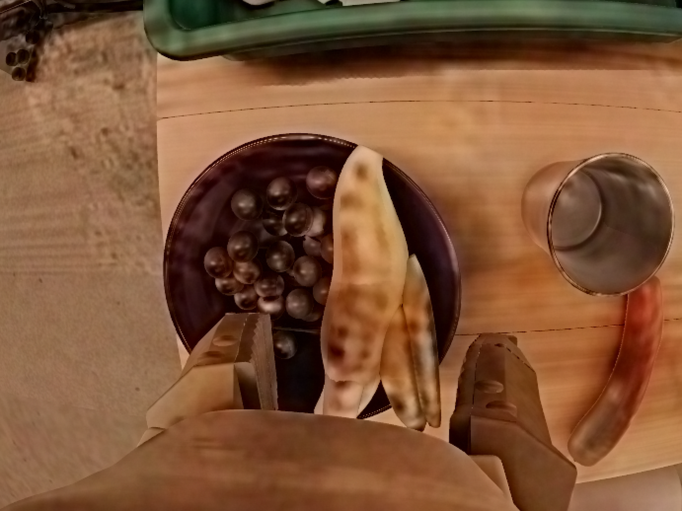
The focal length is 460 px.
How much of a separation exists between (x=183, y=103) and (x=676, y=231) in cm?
35.6

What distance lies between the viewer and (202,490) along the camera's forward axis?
4.2 centimetres

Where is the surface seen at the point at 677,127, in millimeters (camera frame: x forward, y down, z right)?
(246, -88, 230)

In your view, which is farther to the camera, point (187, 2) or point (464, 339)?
point (464, 339)

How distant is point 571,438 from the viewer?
28.8 cm

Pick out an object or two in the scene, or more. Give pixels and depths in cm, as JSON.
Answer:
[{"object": "metal cup", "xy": [600, 254], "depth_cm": 24.3}, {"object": "half peeled toy banana", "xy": [373, 283], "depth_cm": 19.9}]

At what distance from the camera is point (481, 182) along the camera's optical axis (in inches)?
10.79

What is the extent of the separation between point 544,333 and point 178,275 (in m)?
0.238

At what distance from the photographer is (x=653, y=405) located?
0.290 m

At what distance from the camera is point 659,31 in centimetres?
17.0

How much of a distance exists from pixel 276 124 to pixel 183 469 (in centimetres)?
25.9

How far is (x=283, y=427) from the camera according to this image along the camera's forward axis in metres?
0.071

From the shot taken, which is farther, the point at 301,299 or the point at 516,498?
the point at 301,299

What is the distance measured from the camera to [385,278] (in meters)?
0.199

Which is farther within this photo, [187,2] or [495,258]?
[495,258]

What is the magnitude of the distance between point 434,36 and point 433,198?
0.329 feet

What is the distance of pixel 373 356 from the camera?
0.211m

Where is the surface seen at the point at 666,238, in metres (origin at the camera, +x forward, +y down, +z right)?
(0.193, -0.008, 0.166)
